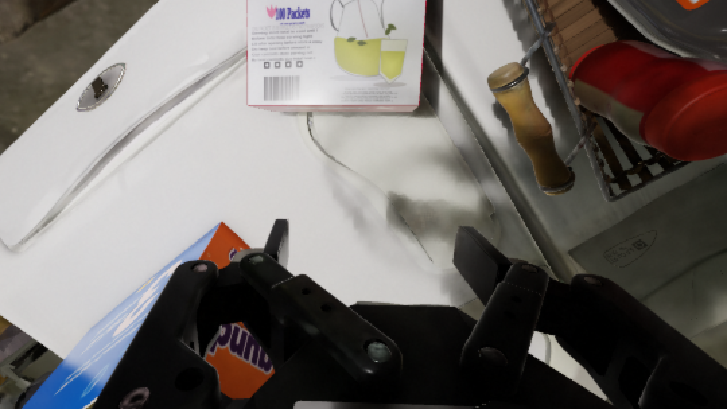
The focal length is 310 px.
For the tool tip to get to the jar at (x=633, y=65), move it 0.233 m right, 0.092 m up and 0.124 m forward.
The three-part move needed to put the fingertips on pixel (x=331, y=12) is 0.019 m left, 0.132 m up and 0.123 m forward.
